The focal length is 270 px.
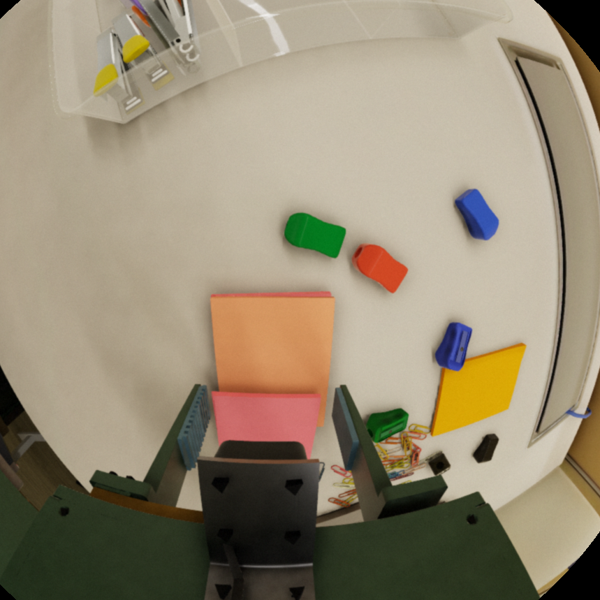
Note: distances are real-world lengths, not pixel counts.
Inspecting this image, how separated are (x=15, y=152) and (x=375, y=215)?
0.31 m

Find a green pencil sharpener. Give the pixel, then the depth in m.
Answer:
(295, 228), 0.147 m

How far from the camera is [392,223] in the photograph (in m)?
0.17

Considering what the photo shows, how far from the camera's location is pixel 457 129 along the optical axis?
0.15 m

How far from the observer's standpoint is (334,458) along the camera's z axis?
0.22 meters

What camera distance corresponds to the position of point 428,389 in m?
0.20

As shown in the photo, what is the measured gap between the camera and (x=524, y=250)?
17.9 centimetres

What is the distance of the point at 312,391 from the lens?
18.2 cm

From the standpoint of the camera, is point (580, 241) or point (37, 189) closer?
point (37, 189)

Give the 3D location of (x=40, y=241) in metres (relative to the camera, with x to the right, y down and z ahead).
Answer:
(-0.208, -0.049, 0.146)

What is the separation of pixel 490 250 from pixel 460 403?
13.4cm

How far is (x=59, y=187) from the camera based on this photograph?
137 millimetres

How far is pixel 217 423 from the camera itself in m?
0.18

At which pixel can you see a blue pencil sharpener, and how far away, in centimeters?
(455, 353), 17.9 centimeters

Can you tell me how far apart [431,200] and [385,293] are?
0.07m

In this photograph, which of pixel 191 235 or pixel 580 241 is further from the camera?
pixel 580 241

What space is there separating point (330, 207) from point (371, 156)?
45mm

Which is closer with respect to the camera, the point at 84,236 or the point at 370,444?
the point at 370,444

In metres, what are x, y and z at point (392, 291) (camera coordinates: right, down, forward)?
(0.059, -0.005, 0.167)
